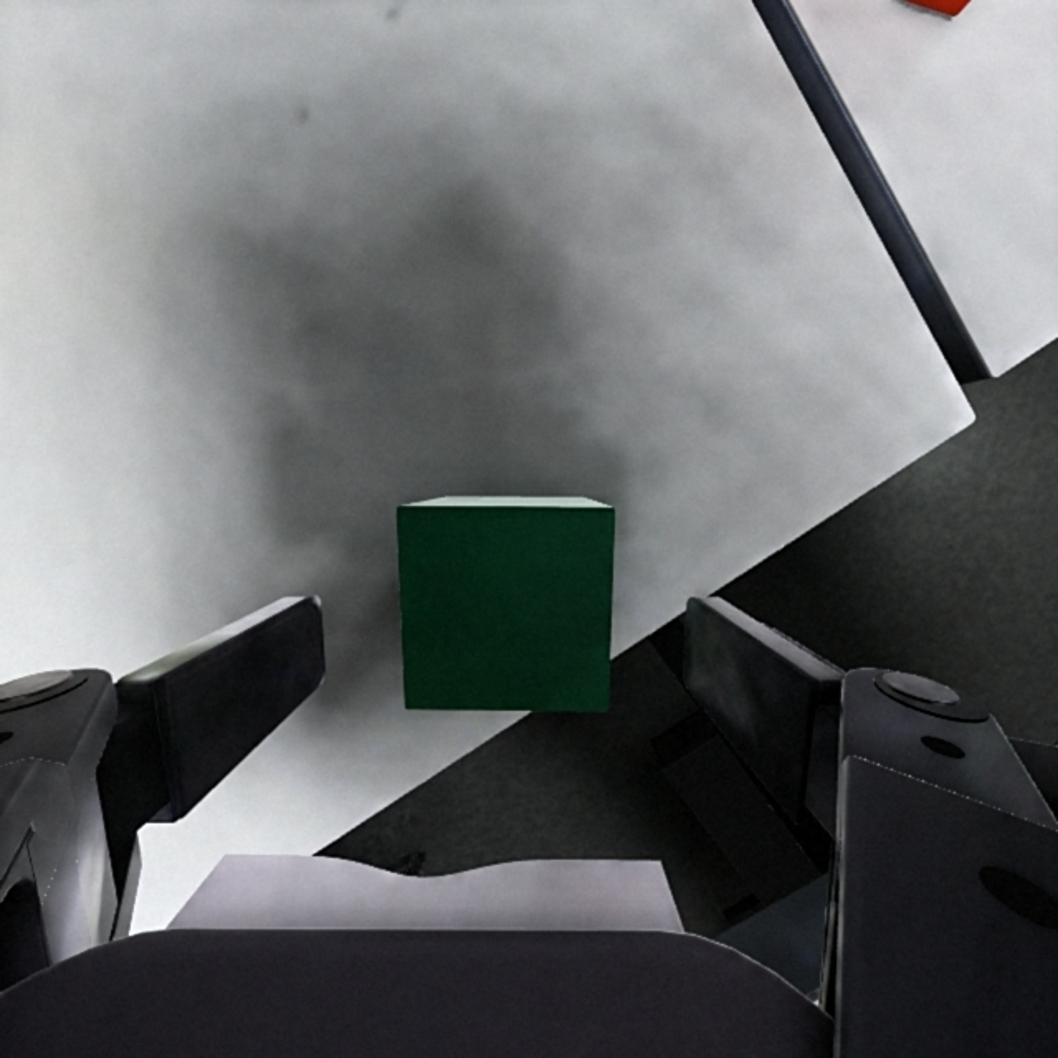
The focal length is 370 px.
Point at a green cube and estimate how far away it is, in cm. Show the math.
Location: (518, 622)
Edge pixels: (503, 710), (505, 497)
Size in pixels = √((505 − 503)² + (710 − 497)²) = 213 px
Real size ≈ 5.1 cm
Distance from the camera = focal length × real size ÷ size in pixels = 370 × 5.1 ÷ 213 = 8.9 cm
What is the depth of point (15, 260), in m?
0.122
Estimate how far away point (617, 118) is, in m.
0.116
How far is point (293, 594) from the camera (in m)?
0.137
